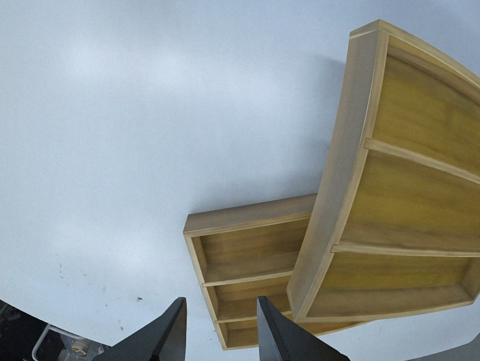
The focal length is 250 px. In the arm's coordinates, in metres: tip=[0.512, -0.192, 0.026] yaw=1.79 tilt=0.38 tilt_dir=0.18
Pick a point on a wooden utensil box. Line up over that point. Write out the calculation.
Wooden utensil box: at (386, 163)
Going straight down, the gripper lands at: (225, 228)
Gap right in the picture: about 0.120 m
Gap up in the picture: about 0.084 m
Picture right, in the arm's axes = (cos(yaw), sin(yaw)) = (cos(1.79), sin(1.79)) = (-0.217, 0.976)
Picture up, in the arm's axes = (-sin(yaw), cos(yaw)) = (-0.976, -0.217)
Move = gap right * picture right + gap up * picture up = 0.120 * (-0.217, 0.976) + 0.084 * (-0.976, -0.217) = (-0.108, 0.099) m
New position = tip + move = (0.512, -0.192) + (-0.108, 0.099) = (0.404, -0.093) m
Distance to move = sqrt((-0.108)^2 + 0.099^2) = 0.147 m
Lined up already (within 0.02 m)? 0.147 >= 0.02, so no
